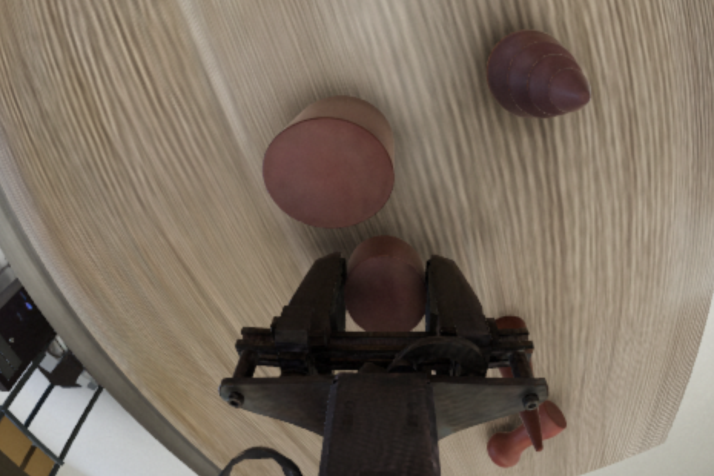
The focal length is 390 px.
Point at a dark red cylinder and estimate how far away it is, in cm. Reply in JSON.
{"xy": [312, 158], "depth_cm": 11.5}
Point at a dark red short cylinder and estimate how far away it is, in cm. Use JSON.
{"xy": [398, 306], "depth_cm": 15.6}
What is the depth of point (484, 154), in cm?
15.6
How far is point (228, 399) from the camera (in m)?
0.105
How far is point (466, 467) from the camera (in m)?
0.276
